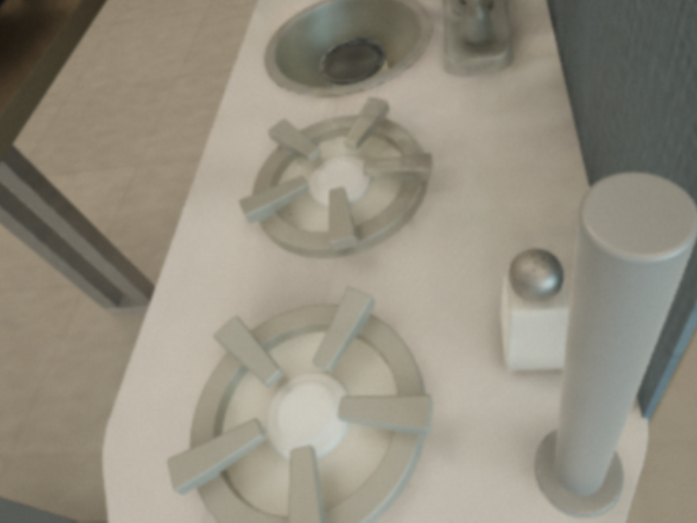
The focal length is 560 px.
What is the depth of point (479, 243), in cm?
36.2
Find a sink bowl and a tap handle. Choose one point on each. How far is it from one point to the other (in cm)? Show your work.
Sink bowl: pixel (303, 75), depth ≈ 57.3 cm
Tap handle: pixel (474, 7), depth ≈ 44.5 cm
Offset across the image ≈ 16.0 cm
Depth offset = 57.3 − 44.5 = 12.8 cm
Total distance = √(offset across the image² + depth offset²) = √(16.0² + 12.8²) = 20.5 cm
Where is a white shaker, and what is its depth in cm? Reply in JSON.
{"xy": [530, 341], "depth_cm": 28.2}
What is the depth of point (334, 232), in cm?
35.9
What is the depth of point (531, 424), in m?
0.287
